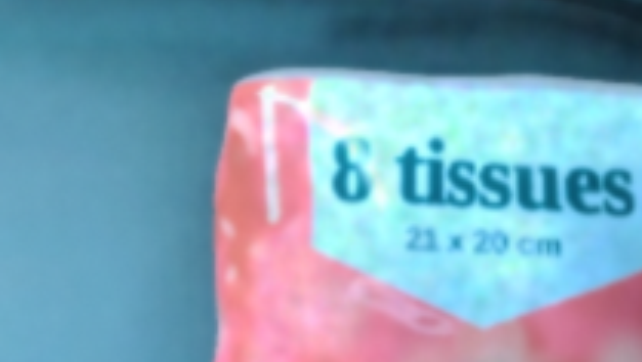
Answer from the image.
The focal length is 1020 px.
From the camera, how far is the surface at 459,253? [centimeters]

9.7 cm

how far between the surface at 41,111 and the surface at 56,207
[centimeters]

1.2 cm

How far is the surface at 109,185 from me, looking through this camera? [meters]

0.129 m

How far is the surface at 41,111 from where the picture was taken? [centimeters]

12.9 cm

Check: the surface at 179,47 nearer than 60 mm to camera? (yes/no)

no

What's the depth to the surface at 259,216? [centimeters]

10.2 cm

